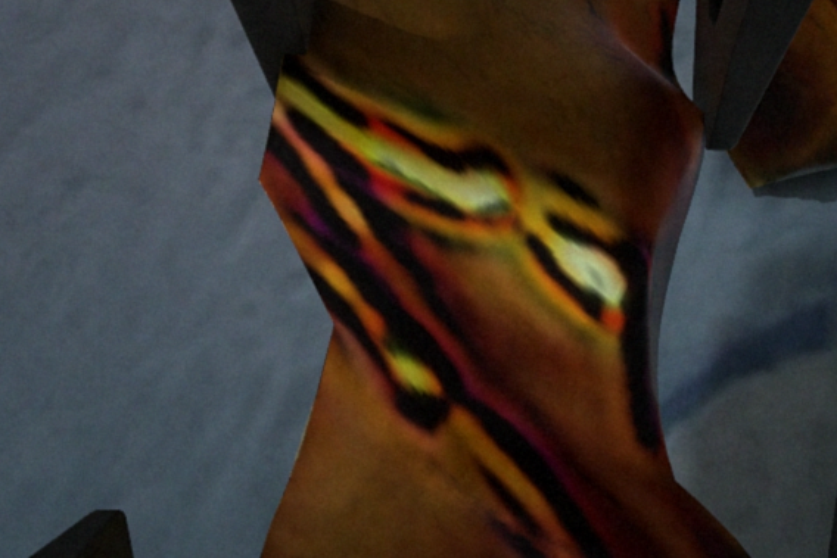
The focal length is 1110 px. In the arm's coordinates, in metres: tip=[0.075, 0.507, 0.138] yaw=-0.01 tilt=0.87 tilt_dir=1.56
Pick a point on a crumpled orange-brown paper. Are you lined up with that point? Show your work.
Crumpled orange-brown paper: pixel (497, 92)
Going straight down, the gripper lands: below the image
Gap right in the image ~ 0.002 m
Gap up in the image ~ 0.044 m
Image right, in the arm's axes = (cos(yaw), sin(yaw)) = (cos(-0.01), sin(-0.01)) = (1.000, -0.010)
Image up, in the arm's axes = (-sin(yaw), cos(yaw)) = (0.010, 1.000)
Move = gap right * image right + gap up * image up = 0.002 * (1.000, -0.010) + 0.044 * (0.010, 1.000) = (0.002, 0.044) m
Target = tip + move = (0.075, 0.507) + (0.002, 0.044) = (0.077, 0.551) m
Distance to move = sqrt(0.002**2 + 0.044**2) = 0.044 m
Lined up (within 0.02 m)? 0.044 >= 0.02, so no
